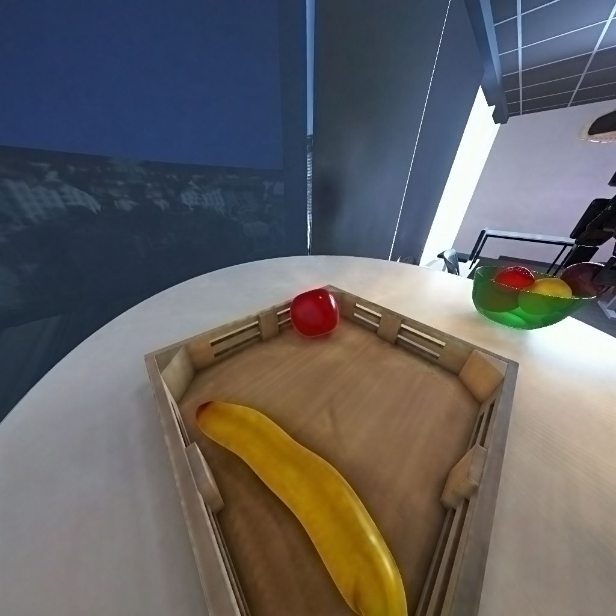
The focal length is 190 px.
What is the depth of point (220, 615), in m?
0.081
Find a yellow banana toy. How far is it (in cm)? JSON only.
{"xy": [369, 579], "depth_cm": 9.1}
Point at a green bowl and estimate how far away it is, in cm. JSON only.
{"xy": [536, 315], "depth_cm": 31.2}
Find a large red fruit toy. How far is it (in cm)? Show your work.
Pixel: (318, 321)
Edges: (291, 321), (337, 305)
Size in pixels = √((337 - 291)² + (321 - 305)²) = 49 px
True size ≈ 7.5 cm
Distance from the camera = focal length × true size / size in pixels = 190 × 7.5 / 49 = 29.1 cm
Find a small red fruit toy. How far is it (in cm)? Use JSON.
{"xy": [517, 281], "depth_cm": 31.2}
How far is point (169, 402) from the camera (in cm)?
16.3
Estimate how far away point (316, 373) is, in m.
0.253
